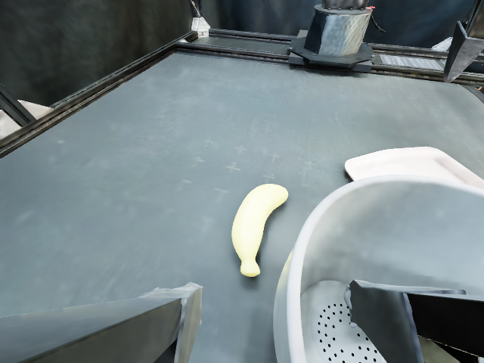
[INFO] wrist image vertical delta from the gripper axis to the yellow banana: 13 mm up.
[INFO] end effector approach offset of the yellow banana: 79 mm.
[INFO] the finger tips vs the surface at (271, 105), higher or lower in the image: Lower.
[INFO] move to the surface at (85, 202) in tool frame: 189 mm to the left, 30 mm up, 128 mm forward.
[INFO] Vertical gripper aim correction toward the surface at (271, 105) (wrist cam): Up.
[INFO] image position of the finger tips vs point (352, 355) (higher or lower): Higher.
